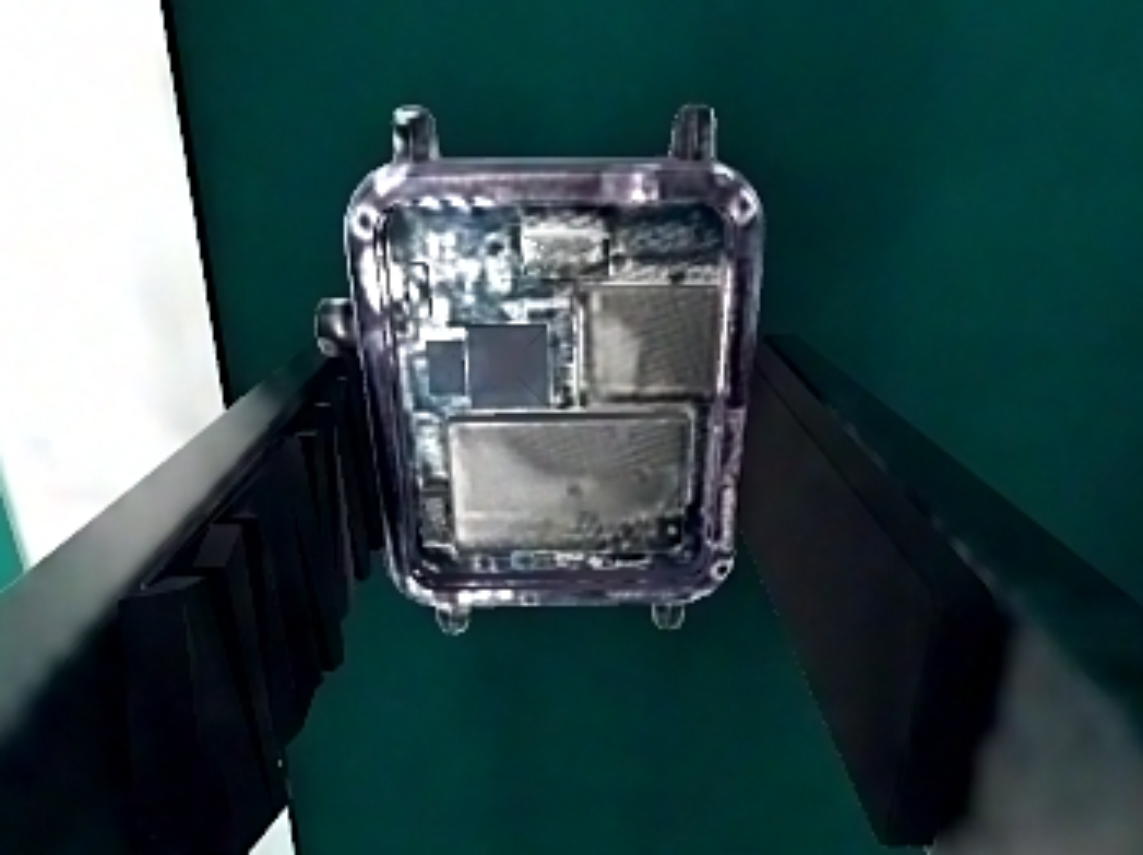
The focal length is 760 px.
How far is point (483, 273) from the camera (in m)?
0.073
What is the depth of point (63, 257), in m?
0.104
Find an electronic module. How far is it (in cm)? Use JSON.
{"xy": [607, 352], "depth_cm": 7.5}
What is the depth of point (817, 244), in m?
0.109
